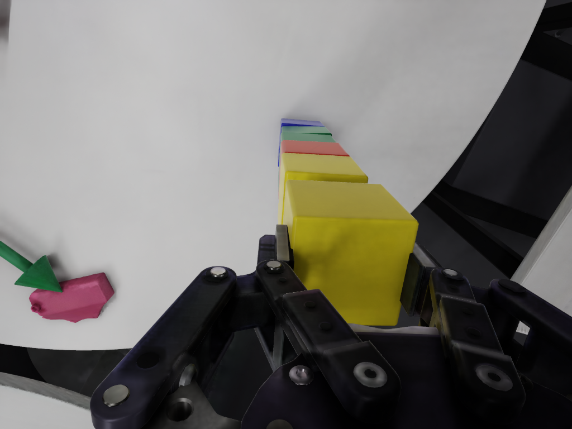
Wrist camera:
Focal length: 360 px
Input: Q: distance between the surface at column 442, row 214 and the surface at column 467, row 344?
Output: 97.0 centimeters
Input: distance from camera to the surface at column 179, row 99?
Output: 43.1 centimeters
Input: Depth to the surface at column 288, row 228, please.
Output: 15.5 centimeters
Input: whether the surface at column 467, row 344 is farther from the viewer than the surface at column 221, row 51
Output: no
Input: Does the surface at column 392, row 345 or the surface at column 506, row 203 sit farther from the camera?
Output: the surface at column 506, row 203
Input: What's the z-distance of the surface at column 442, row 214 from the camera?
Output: 97.9 centimeters
